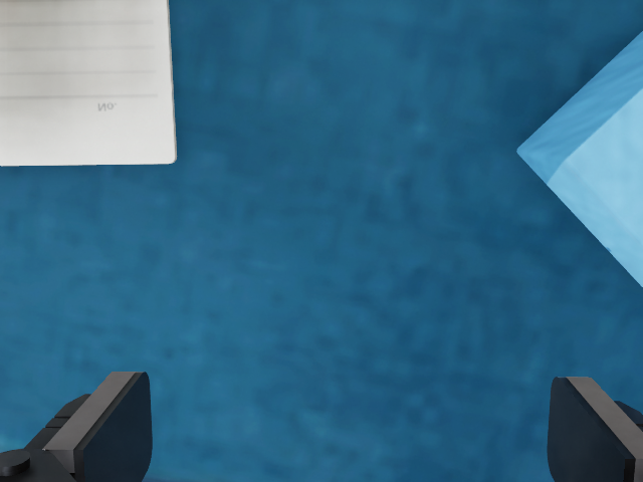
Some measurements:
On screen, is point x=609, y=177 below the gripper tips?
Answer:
no
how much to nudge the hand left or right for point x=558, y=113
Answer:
71 mm to the right
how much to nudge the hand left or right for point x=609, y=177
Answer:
71 mm to the right
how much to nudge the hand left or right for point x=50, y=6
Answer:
101 mm to the left
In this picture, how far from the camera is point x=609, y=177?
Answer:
185 mm
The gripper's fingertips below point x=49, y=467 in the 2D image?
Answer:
no
